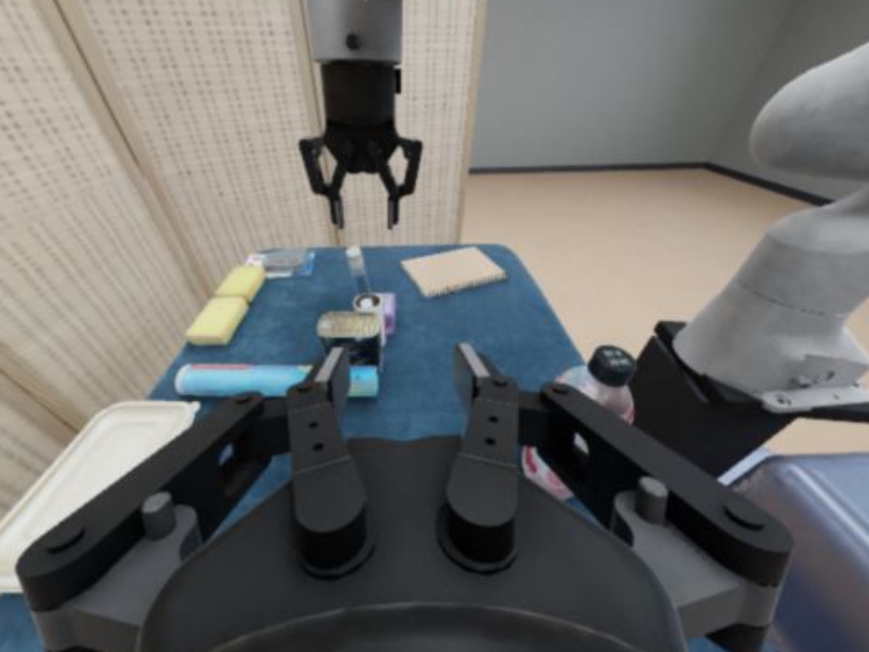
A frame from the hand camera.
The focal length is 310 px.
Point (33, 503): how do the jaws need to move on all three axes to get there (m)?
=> To get to point (33, 503): 0.365 m to the left, 0.202 m down and 0.122 m forward.
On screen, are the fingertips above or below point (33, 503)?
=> In the picture, the fingertips are above point (33, 503).
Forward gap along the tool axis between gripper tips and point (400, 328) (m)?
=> 0.428 m ahead.
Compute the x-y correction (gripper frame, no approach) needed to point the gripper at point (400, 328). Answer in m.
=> To line the gripper up with point (400, 328) in its own frame, it should move 0.003 m to the right and 0.121 m down.
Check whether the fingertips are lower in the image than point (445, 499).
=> No.
